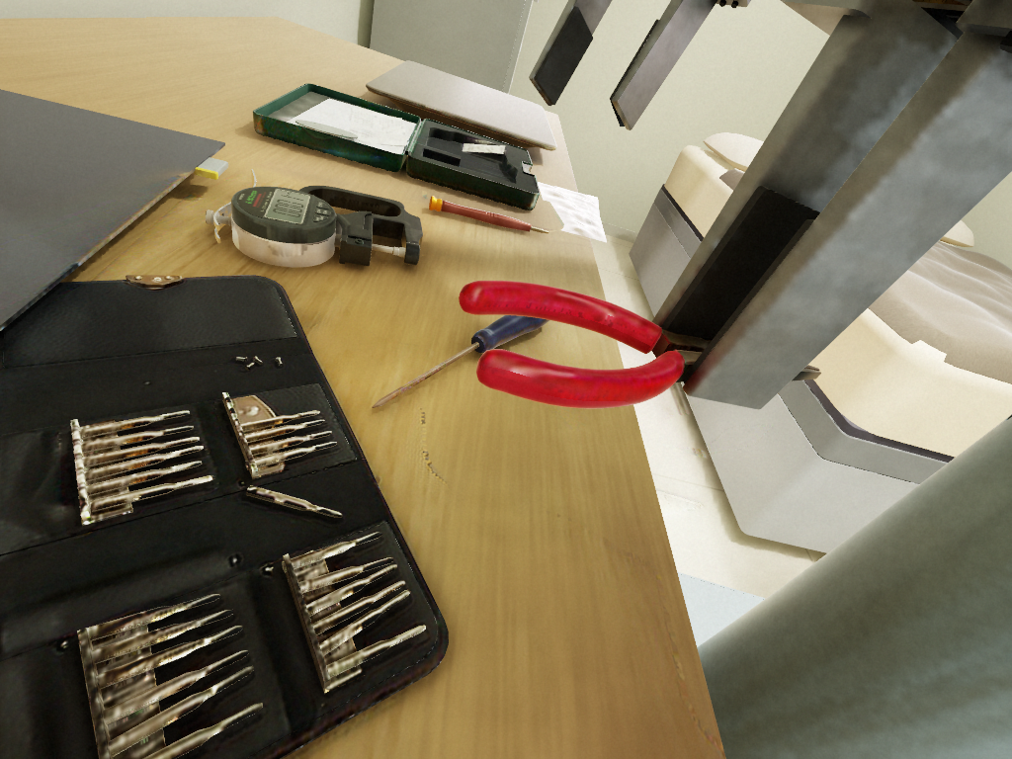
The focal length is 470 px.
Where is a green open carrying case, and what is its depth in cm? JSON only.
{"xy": [504, 175], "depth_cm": 52.3}
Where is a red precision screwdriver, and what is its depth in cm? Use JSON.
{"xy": [441, 207], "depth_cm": 39.6}
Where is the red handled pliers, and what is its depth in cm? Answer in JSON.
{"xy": [625, 381], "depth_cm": 11.6}
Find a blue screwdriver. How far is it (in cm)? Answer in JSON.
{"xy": [504, 327], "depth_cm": 26.5}
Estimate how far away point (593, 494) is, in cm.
20.6
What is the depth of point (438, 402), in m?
0.222
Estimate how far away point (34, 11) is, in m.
0.499
